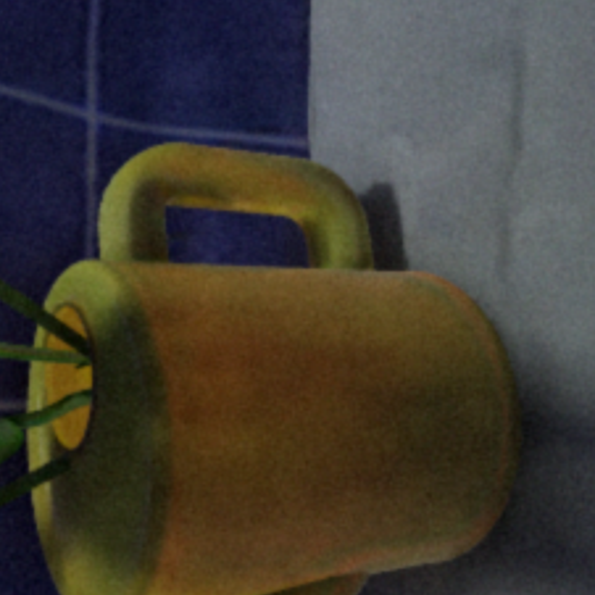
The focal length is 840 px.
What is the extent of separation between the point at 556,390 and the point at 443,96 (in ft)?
0.328

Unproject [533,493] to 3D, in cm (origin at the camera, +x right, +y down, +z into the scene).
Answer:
(6.6, 5.6, 24.2)

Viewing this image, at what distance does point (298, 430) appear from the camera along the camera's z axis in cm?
20.3

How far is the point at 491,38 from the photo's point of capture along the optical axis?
0.260m

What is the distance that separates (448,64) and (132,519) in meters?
0.171

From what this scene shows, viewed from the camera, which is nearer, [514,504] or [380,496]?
[380,496]

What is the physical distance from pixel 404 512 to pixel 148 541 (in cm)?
7.4

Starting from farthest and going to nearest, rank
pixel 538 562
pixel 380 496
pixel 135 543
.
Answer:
pixel 538 562 → pixel 380 496 → pixel 135 543

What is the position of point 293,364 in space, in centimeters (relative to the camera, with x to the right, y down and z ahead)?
(-0.1, 1.7, 20.8)

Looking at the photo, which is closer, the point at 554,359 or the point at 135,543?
the point at 135,543

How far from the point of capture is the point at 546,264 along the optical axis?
24.1cm

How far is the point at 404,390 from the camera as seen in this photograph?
22.3 centimetres

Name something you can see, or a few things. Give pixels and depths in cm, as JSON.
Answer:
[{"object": "yellow watering can", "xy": [219, 480], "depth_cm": 19.0}]

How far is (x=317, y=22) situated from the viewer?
33.1cm

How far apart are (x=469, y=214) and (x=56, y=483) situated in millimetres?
147

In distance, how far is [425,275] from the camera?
0.895 feet

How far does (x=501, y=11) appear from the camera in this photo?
25.7cm

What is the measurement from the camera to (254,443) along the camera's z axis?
0.196 metres
